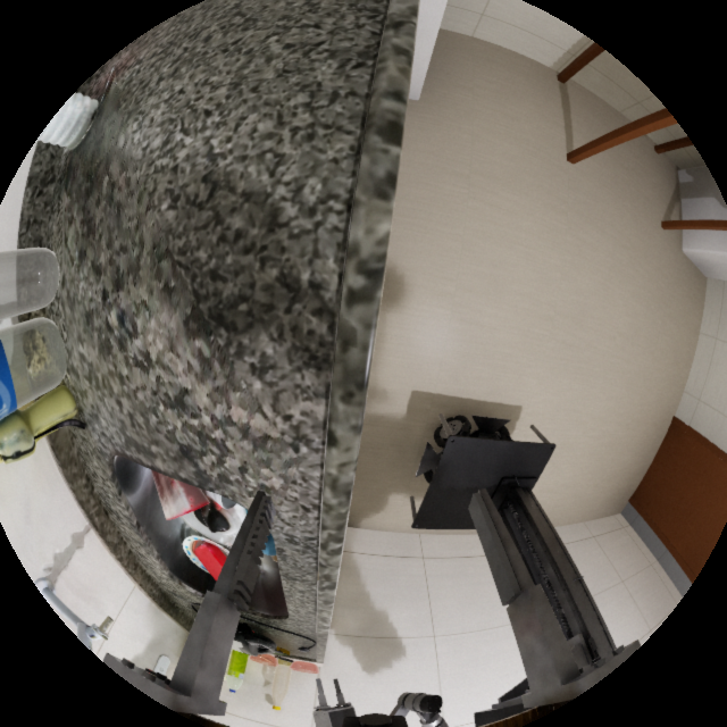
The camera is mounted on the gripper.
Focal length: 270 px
If you measured from the camera, how much farther would the point at (x=516, y=372) be than the yellow bottle at (x=63, y=408), in mm? 912
How far does the yellow bottle at (x=63, y=408) sit from the point at (x=584, y=170), in mm? 1927
For this image, determine the depth of the point at (x=376, y=117). (in mm) 142
